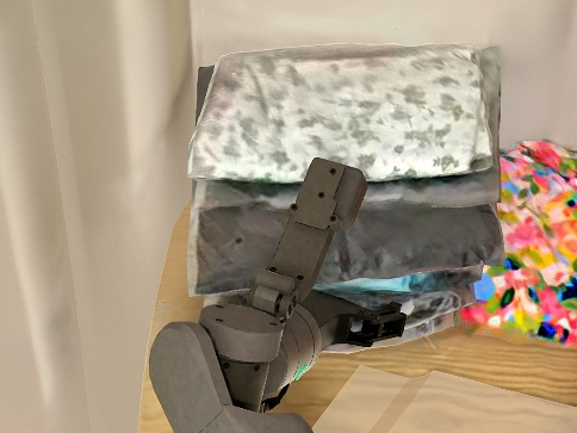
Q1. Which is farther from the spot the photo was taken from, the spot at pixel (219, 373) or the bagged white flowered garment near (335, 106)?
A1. the bagged white flowered garment near (335, 106)

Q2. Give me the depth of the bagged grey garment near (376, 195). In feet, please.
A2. 5.5 feet

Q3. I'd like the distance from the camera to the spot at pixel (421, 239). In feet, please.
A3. 5.4 feet

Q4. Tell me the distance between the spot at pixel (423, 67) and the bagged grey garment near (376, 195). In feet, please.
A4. 0.5 feet

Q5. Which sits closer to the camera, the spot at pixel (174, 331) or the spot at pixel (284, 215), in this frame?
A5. the spot at pixel (174, 331)

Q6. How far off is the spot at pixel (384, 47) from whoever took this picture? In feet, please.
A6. 5.8 feet

